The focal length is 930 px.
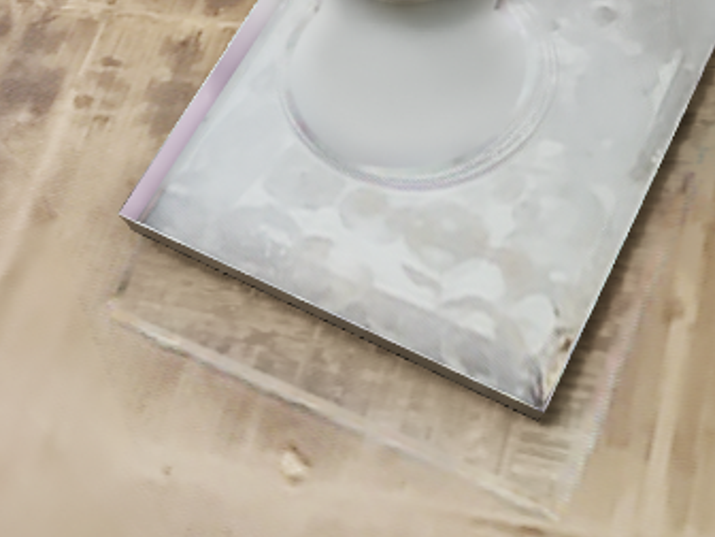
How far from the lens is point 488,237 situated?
546 millimetres

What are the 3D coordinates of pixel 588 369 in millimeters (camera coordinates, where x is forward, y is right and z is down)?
(502, 128, 56)

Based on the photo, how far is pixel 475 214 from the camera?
0.56m

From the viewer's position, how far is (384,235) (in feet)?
1.84

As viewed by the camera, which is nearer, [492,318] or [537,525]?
[537,525]

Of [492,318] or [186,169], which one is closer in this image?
[492,318]

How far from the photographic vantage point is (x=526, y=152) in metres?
0.57

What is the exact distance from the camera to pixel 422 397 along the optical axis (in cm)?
51.9

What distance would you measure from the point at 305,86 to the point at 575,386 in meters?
0.27

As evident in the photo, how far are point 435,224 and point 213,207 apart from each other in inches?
5.56

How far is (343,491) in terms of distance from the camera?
50.7 cm

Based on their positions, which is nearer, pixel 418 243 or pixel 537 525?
pixel 537 525

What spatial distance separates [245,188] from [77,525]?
0.22 metres

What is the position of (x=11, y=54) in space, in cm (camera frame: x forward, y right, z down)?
(70.0, -24.8, -15.3)

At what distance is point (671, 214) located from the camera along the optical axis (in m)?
0.53

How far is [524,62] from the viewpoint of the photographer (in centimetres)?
59.6
